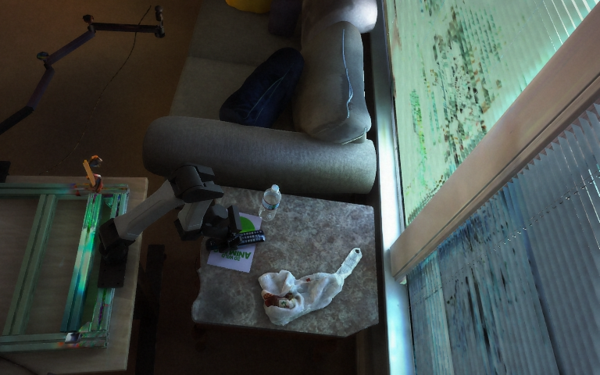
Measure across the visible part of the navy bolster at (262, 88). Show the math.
Real size ≈ 21.7 cm
Opposite edges: (249, 76), (284, 109)
Size in pixels = √((284 − 249)² + (109 − 76)²) = 48 px
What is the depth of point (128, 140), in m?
2.33
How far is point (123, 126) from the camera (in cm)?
237.4
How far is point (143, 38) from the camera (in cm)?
277.2
